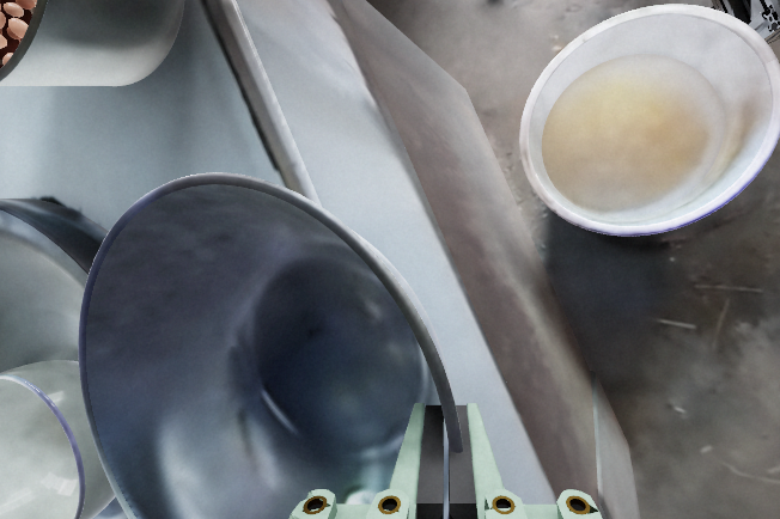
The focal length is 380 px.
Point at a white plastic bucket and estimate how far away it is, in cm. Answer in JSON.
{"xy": [589, 151], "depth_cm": 67.6}
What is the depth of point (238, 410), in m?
0.242
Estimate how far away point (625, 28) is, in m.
0.539
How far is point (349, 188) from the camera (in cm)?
27.0
